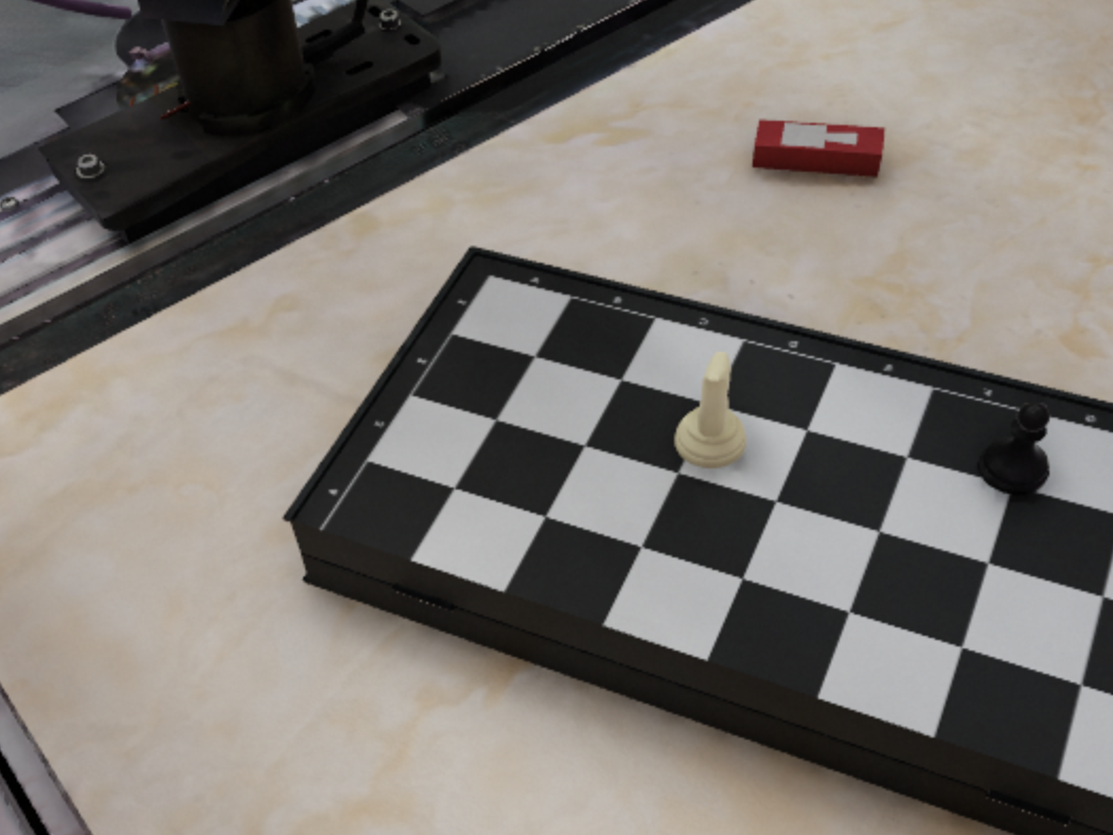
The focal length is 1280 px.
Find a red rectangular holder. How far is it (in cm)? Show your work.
Pixel: (810, 138)
Endpoints: (754, 143), (881, 152)
Span in pixels = sqrt((881 - 754)**2 + (152 - 143)**2) = 127 px
Physical span ~ 5.7 cm
Distance from the camera = focal length * physical span / span in pixels = 1280 * 5.7 / 127 = 57.4 cm
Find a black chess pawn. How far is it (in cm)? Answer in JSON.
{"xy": [1018, 477], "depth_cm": 43.2}
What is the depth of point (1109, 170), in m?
0.587
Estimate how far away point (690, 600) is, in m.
0.423
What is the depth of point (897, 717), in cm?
39.1
